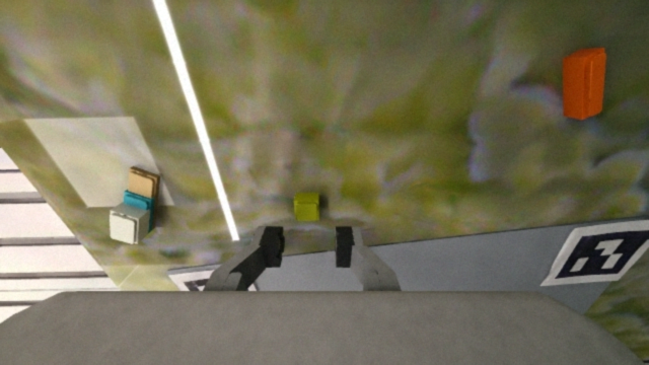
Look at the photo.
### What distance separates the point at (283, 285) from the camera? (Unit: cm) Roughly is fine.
18 cm

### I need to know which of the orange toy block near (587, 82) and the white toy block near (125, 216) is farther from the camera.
The white toy block

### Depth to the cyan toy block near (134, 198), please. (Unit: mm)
128 mm

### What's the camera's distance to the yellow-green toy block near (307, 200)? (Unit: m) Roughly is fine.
0.13 m

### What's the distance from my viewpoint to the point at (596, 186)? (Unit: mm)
136 mm

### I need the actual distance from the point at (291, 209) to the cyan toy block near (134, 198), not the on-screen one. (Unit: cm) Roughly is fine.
10 cm

